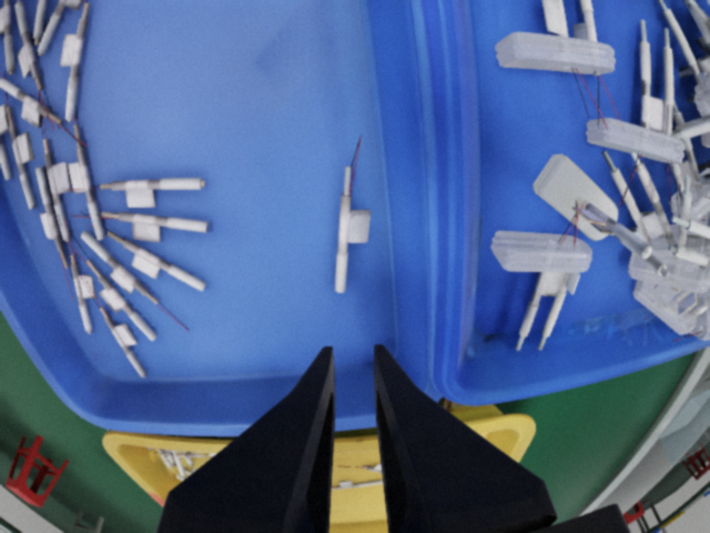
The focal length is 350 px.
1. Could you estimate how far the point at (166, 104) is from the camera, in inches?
4.8 in
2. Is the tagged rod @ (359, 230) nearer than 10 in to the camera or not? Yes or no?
yes
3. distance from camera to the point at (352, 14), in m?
0.112 m
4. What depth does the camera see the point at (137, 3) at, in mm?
98 mm
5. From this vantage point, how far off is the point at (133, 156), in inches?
5.2 in
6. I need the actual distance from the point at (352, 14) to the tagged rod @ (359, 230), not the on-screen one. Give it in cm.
9.3 cm
